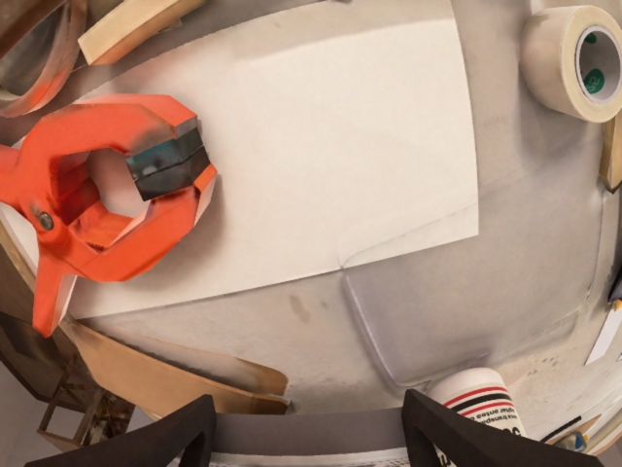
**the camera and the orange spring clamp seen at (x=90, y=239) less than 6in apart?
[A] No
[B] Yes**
[B] Yes

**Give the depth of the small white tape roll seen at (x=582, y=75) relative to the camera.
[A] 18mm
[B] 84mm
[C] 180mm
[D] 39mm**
[B] 84mm

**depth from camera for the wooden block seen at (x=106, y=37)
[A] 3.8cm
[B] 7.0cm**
[B] 7.0cm

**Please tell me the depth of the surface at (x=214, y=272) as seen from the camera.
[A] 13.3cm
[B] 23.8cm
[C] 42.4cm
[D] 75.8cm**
[A] 13.3cm

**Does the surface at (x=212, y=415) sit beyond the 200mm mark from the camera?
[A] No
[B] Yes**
[A] No

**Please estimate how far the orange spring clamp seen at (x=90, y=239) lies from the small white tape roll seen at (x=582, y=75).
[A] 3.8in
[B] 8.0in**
[B] 8.0in

